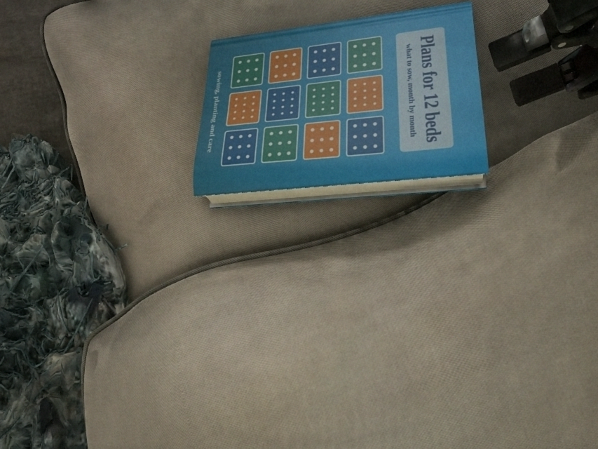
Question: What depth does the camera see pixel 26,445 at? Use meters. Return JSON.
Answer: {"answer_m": 0.625}

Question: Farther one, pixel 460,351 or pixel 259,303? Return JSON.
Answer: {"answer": "pixel 259,303"}

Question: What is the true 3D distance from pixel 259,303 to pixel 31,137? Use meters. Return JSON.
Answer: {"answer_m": 0.364}

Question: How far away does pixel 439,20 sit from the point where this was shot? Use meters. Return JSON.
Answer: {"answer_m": 0.464}

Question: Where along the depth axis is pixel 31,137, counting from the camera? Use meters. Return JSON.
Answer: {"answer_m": 0.636}

